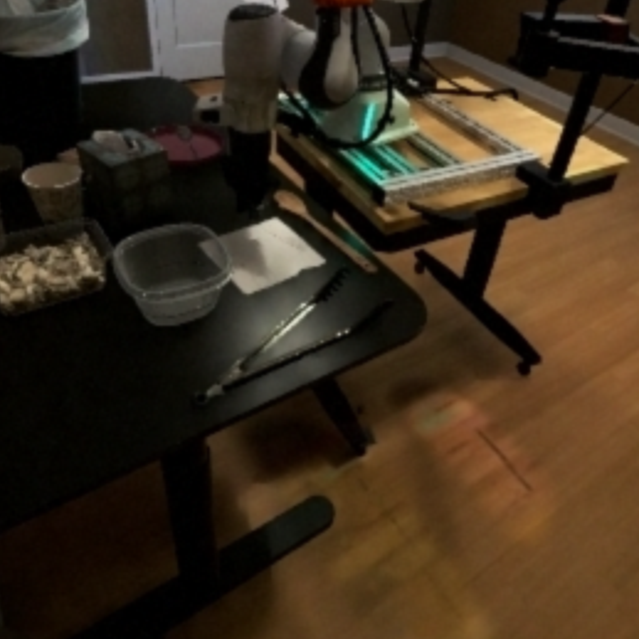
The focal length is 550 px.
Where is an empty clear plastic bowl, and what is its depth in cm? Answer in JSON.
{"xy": [146, 260], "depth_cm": 86.5}
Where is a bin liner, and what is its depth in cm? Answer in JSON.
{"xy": [18, 18], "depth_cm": 104.9}
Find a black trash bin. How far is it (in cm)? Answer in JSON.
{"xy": [25, 99], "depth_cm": 116.4}
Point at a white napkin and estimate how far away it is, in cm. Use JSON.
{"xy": [275, 240], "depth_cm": 101.9}
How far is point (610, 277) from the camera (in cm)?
232.3
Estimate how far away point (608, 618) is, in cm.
124.4
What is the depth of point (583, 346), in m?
1.960
